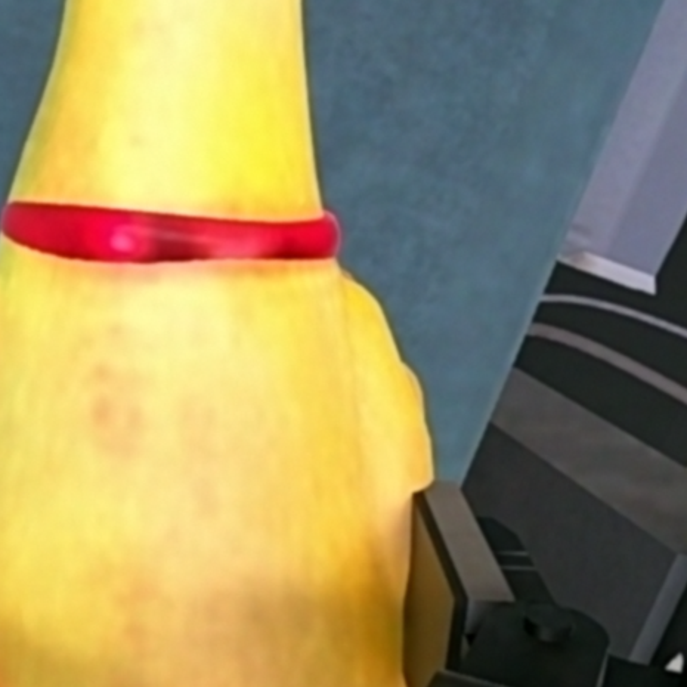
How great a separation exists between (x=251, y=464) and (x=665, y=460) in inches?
20.52

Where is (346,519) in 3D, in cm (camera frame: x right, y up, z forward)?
(0.0, -2.2, 13.9)

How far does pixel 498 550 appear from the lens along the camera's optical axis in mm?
141

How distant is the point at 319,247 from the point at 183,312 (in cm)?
2.1

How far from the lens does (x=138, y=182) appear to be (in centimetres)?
13.1

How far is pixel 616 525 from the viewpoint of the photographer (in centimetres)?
44.1

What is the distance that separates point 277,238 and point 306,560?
3.8cm

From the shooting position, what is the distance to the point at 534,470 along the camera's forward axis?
49.7 centimetres

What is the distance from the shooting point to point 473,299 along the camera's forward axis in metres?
0.35

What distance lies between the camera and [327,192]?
0.32 metres

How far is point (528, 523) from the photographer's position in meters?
0.49

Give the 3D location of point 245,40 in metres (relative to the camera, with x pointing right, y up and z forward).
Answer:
(-0.011, 0.035, 0.135)

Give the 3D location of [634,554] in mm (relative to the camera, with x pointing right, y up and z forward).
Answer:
(109, -80, 428)

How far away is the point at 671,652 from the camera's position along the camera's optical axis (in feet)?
1.35

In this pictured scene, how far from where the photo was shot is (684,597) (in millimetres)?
414
